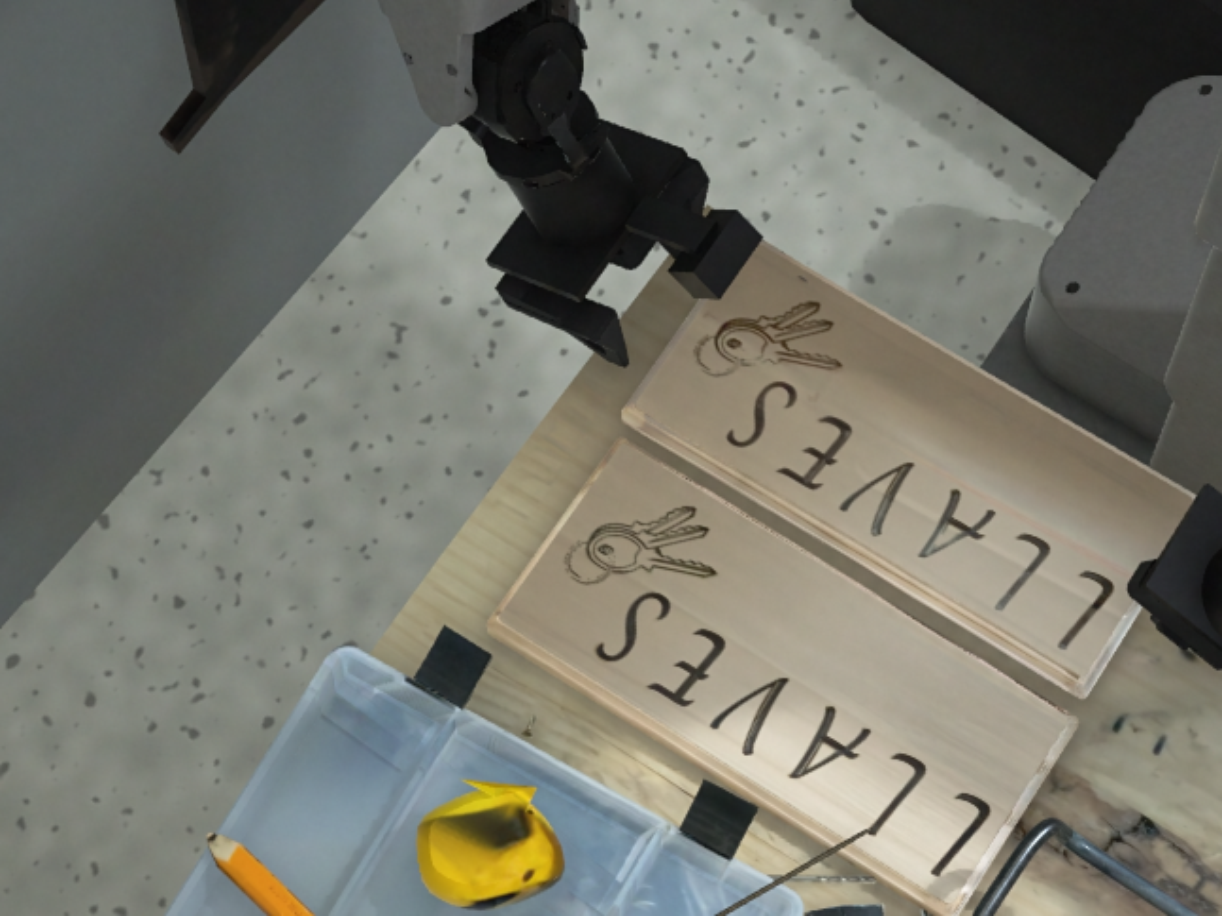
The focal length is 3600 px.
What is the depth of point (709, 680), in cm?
190.3
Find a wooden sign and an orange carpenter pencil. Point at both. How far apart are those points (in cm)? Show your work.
Wooden sign: at (977, 480), depth ≈ 194.8 cm
Orange carpenter pencil: at (257, 877), depth ≈ 182.5 cm
Offset across the image ≈ 42.2 cm
Depth offset = 194.8 − 182.5 = 12.3 cm
Straight-line distance = √(offset across the image² + depth offset²) = √(42.2² + 12.3²) = 44.0 cm
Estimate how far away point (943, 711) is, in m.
1.90
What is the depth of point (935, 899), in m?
1.86
